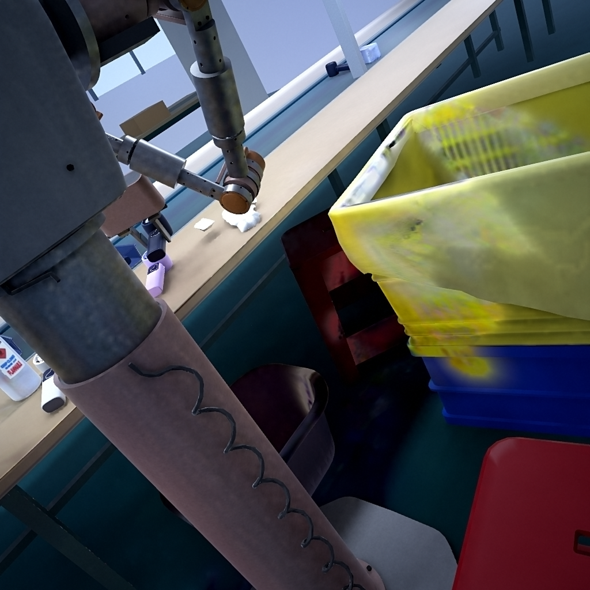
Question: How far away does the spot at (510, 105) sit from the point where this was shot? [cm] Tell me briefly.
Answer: The spot at (510, 105) is at a depth of 112.5cm.

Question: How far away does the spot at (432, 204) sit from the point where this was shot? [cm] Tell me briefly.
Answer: The spot at (432, 204) is at a depth of 84.9cm.

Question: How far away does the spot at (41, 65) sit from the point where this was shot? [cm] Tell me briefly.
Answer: The spot at (41, 65) is at a depth of 50.4cm.

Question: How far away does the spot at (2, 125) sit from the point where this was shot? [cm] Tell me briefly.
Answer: The spot at (2, 125) is at a depth of 47.8cm.

